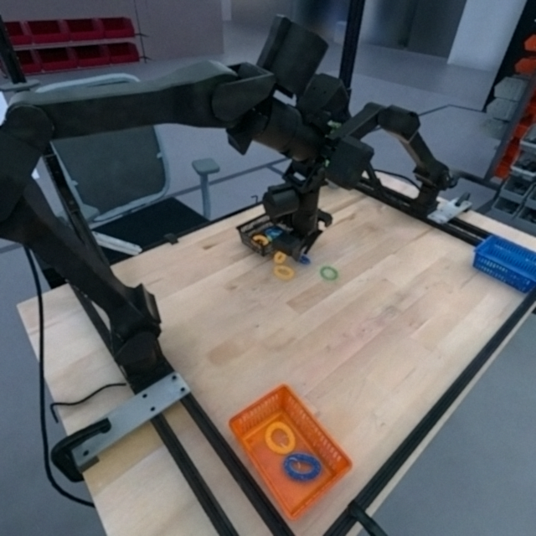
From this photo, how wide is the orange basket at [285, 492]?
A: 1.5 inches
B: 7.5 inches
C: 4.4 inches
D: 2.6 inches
C

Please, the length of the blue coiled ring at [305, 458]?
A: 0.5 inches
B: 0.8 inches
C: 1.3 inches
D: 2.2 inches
D

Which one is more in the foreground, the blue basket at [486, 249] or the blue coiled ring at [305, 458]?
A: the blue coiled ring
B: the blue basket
A

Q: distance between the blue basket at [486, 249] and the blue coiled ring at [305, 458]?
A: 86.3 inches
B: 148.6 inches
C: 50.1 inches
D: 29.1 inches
D

